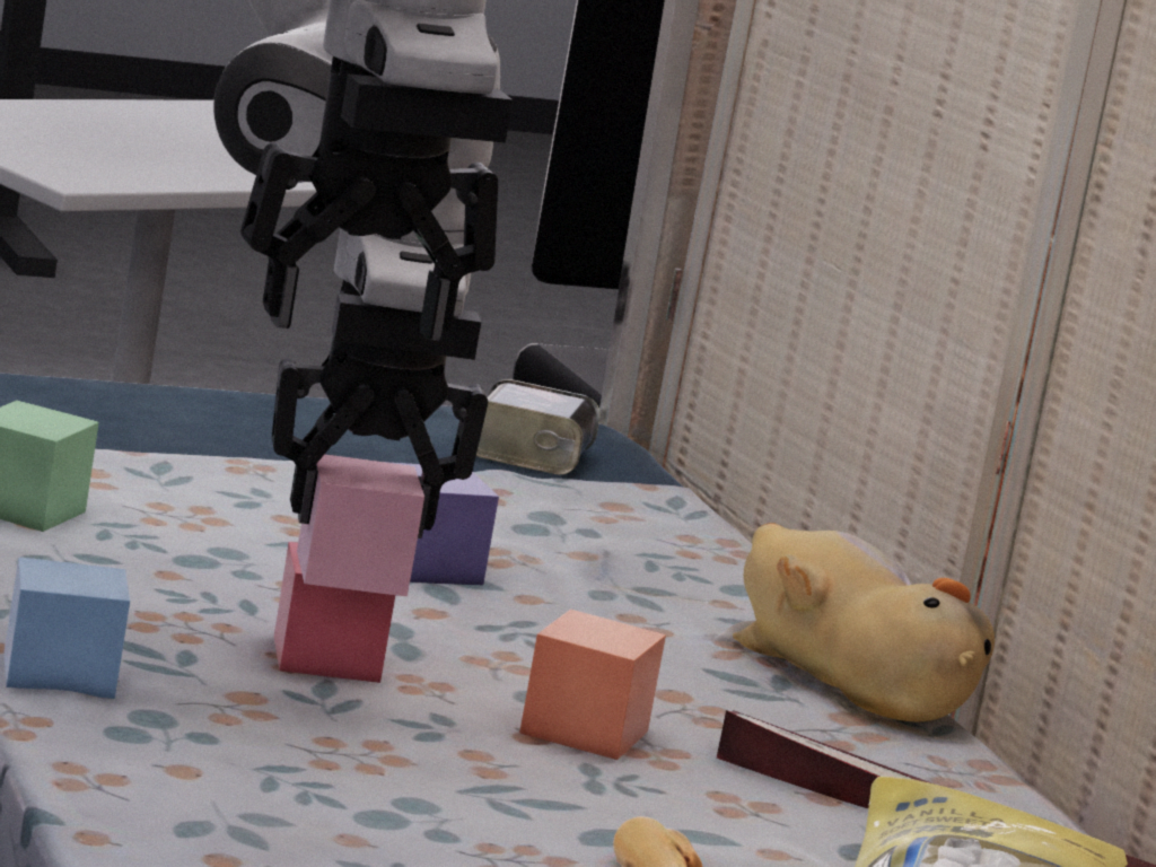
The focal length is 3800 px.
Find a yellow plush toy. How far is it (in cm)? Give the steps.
Position in the image: (899, 644)
Opposite edges: (832, 686), (889, 557)
Apparent size = sqrt((889 - 832)**2 + (686 - 557)**2) = 141 px
True size ~ 10.2 cm
Distance from the camera = focal length * true size / apparent size = 3800 * 10.2 / 141 = 274.9 cm
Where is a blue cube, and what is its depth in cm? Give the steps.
Position in the image: (66, 648)
Opposite edges: (9, 621), (125, 634)
Apparent size = sqrt((125 - 9)**2 + (634 - 621)**2) = 117 px
True size ~ 7.9 cm
Distance from the camera = focal length * true size / apparent size = 3800 * 7.9 / 117 = 256.6 cm
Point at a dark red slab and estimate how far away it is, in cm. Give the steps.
Position in the image: (765, 739)
Opposite edges: (812, 791), (829, 745)
Apparent size = sqrt((829 - 812)**2 + (791 - 745)**2) = 49 px
True size ~ 3.5 cm
Distance from the camera = focal length * true size / apparent size = 3800 * 3.5 / 49 = 271.4 cm
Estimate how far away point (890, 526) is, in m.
3.033
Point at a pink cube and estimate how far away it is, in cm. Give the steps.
Position in the image: (383, 539)
Opposite edges: (310, 518), (418, 532)
Apparent size = sqrt((418 - 310)**2 + (532 - 518)**2) = 109 px
True size ~ 7.1 cm
Distance from the camera = focal length * true size / apparent size = 3800 * 7.1 / 109 = 247.5 cm
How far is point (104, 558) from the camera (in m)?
2.745
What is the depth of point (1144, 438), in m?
2.762
